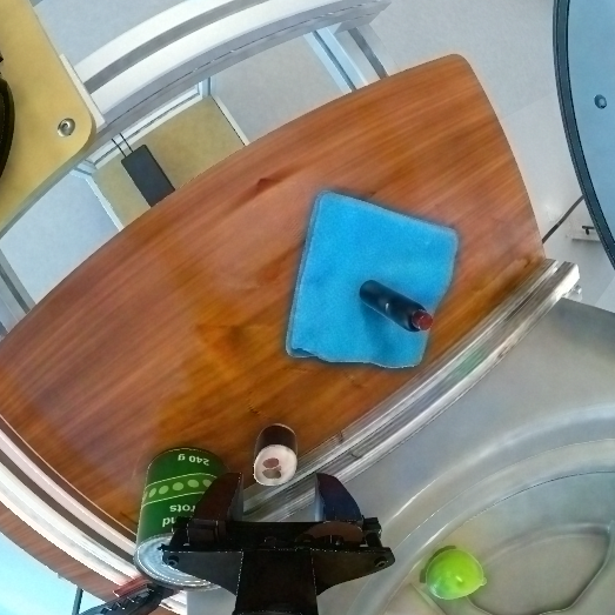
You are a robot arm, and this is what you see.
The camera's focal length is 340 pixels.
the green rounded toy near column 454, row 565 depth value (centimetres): 14.9
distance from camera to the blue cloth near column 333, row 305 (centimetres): 21.1
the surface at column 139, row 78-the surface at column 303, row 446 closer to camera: surface at column 139, row 78
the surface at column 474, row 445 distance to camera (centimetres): 17.8
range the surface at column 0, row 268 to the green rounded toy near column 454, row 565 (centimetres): 37.8
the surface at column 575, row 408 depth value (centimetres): 15.1
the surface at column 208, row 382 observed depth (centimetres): 20.8
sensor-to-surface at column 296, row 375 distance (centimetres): 22.4
